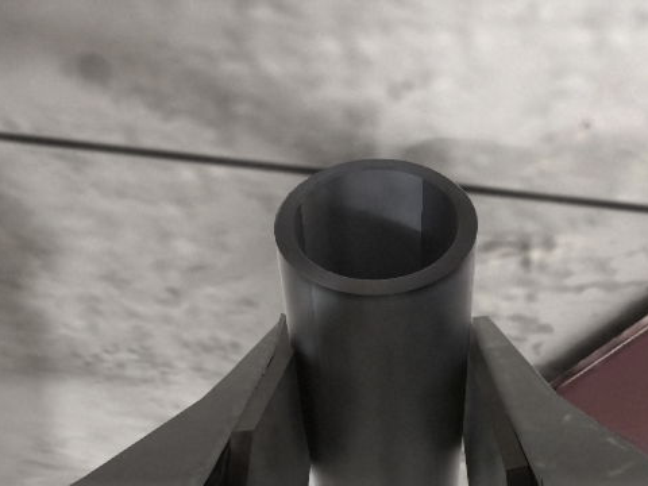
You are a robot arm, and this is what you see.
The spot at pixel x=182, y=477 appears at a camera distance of 8.4 cm.
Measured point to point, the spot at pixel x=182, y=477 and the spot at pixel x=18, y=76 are 7.9 cm apart.
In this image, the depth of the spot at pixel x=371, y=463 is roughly 12.5 cm.
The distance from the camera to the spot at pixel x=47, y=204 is 15.4 cm.
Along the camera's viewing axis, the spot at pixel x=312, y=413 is 12.5 cm out.
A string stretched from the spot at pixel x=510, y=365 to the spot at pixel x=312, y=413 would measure 3.0 cm.
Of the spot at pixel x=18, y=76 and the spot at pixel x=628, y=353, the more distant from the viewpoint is the spot at pixel x=628, y=353.
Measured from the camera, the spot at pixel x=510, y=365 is 11.3 cm away.
